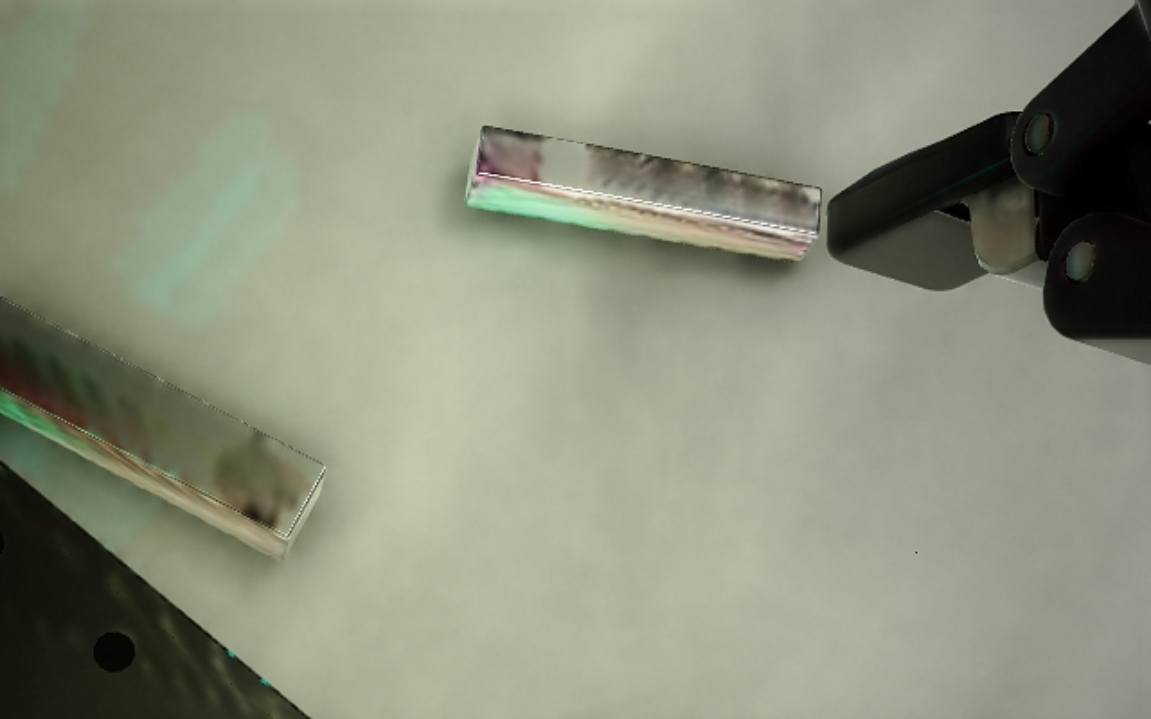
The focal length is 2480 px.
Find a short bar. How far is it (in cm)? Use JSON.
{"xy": [736, 209], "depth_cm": 40.2}
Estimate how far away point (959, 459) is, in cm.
40.7
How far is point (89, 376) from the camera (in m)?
0.37
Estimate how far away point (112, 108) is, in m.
0.40
